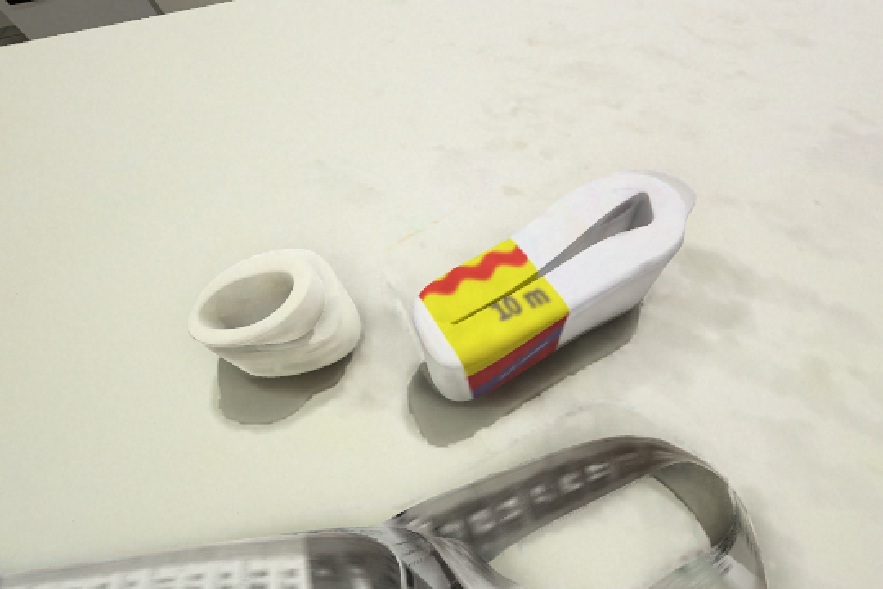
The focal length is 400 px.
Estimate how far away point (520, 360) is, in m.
0.131
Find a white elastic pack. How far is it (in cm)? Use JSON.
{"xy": [501, 308], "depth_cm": 11.6}
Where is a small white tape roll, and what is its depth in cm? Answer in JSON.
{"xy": [300, 324], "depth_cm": 12.6}
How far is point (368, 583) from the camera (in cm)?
11.2
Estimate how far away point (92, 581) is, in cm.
12.3
